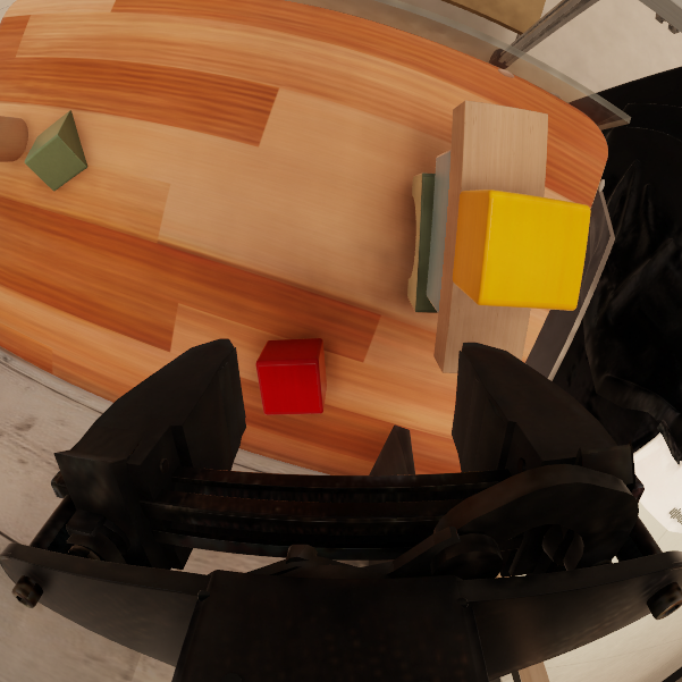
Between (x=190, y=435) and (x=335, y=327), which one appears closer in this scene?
(x=190, y=435)

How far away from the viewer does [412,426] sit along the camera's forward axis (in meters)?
0.23

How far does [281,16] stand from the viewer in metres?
0.15

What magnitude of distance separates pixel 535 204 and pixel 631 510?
73 millimetres

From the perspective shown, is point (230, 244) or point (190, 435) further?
point (230, 244)

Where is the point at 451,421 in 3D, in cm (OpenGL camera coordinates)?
(6.4, -4.7, -22.5)

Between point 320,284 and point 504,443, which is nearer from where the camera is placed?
point 504,443

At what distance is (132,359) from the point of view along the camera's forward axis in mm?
217

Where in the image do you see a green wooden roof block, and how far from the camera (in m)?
[61, 162], 0.167 m

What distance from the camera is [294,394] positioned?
18.7 cm

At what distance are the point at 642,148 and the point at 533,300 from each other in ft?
1.08

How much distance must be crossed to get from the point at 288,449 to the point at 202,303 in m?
0.10

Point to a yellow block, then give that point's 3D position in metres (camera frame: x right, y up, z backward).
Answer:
(507,269), at (0.041, 0.018, -0.091)

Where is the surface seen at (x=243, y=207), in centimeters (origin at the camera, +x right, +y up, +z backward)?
(-4.8, 6.6, -18.6)

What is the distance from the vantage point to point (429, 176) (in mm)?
151

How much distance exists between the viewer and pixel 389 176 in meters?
0.18

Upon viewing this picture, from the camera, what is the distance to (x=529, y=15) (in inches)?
16.10

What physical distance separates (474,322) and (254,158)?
0.425 ft

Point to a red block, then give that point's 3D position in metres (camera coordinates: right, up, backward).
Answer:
(299, 368), at (-0.019, -0.012, -0.182)

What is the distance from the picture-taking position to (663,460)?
292 mm

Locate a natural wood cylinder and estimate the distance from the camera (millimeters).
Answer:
(8, 135), 152 millimeters
